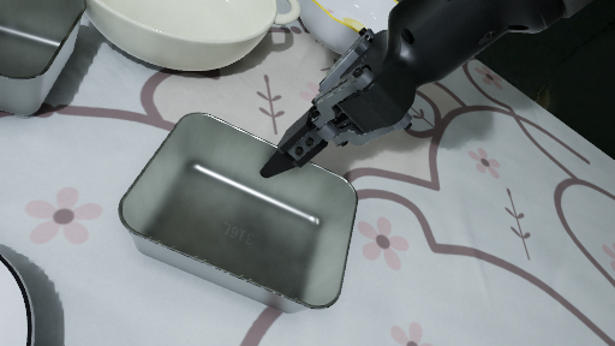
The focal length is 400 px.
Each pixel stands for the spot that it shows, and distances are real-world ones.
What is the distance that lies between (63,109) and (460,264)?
332 mm

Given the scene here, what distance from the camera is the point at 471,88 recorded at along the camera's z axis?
0.547 meters

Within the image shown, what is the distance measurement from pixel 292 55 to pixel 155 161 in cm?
23.7

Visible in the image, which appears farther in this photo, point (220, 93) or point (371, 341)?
point (220, 93)

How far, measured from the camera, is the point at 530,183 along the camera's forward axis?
0.462 metres

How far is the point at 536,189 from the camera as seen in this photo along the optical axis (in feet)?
1.509

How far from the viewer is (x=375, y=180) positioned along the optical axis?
0.365m

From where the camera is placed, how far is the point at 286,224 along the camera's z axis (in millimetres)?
299

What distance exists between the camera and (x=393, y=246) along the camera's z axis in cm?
32.7

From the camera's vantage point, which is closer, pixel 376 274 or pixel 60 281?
pixel 60 281

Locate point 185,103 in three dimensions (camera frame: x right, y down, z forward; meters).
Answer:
(-0.100, -0.057, 0.332)

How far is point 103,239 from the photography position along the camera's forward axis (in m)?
0.243

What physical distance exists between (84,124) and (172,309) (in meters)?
0.147

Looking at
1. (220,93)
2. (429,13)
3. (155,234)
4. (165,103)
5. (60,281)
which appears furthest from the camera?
(220,93)

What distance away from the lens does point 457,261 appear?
0.345 m

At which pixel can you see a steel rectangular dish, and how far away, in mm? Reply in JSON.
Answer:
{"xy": [224, 214], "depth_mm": 283}

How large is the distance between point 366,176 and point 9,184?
0.862ft

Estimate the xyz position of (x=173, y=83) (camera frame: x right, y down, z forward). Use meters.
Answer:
(-0.113, -0.076, 0.340)
